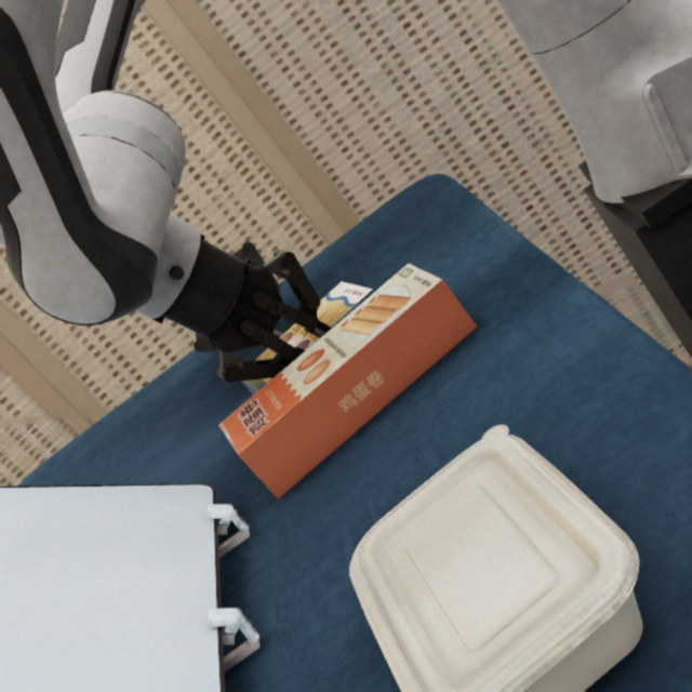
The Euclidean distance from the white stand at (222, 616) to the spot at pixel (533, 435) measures 23.9 cm.
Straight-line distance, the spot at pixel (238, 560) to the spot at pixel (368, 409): 16.1 cm.
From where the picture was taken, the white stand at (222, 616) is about 64.8 cm away.
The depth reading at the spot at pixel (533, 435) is 65.1 cm.
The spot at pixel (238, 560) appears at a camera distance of 77.3 cm.
